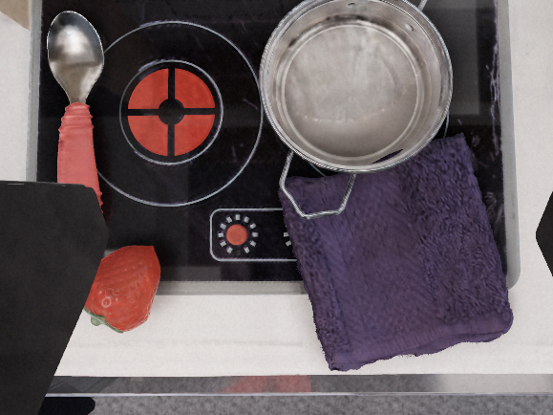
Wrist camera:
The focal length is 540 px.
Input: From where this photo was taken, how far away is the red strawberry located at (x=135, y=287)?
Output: 27.7 cm
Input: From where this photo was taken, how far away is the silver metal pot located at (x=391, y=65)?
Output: 30.4 cm
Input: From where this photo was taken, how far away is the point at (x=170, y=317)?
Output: 31.3 cm
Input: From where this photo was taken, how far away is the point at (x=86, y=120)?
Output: 30.4 cm
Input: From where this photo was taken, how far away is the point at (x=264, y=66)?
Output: 27.9 cm
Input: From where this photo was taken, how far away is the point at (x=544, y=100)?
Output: 30.4 cm
